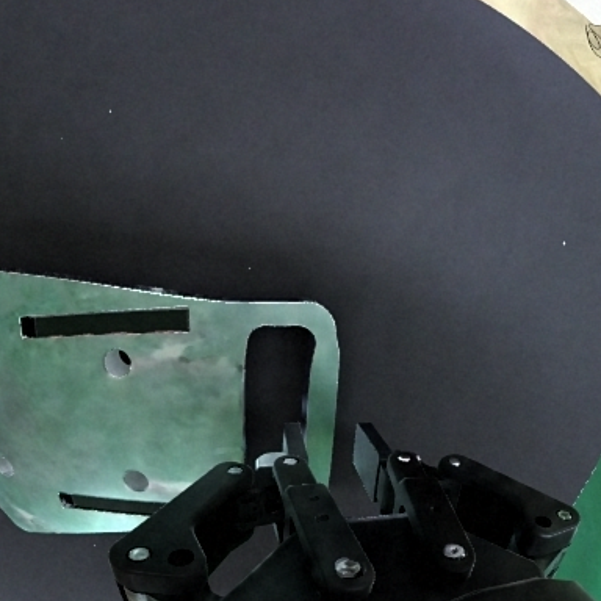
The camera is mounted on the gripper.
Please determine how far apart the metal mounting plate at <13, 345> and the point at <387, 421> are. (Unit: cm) 22.1 centimetres
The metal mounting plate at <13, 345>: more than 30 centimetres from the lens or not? Nope
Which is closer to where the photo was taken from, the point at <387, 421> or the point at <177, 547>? The point at <177, 547>
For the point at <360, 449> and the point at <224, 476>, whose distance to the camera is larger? The point at <360, 449>
